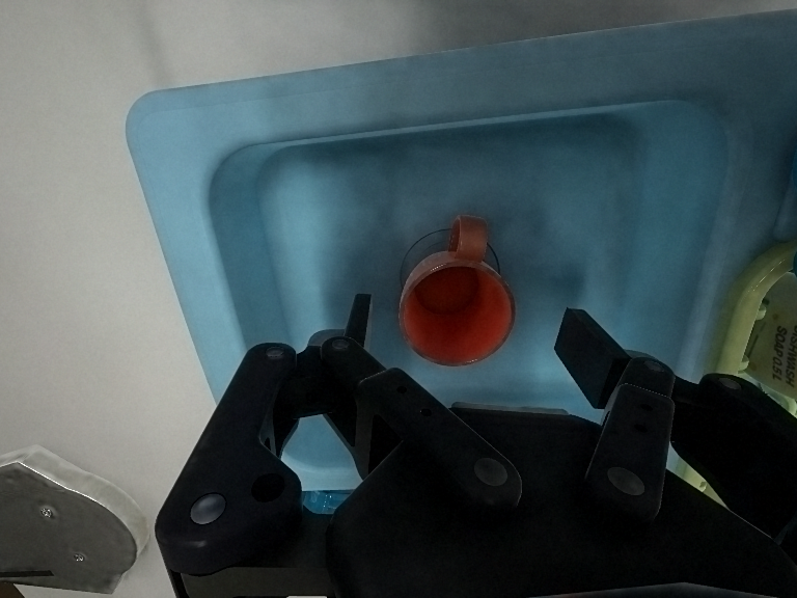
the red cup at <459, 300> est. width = 5.1 centimeters
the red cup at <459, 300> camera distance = 22.6 centimeters
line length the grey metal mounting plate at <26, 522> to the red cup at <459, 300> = 46.3 centimeters
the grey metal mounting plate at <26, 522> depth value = 35.7 centimeters
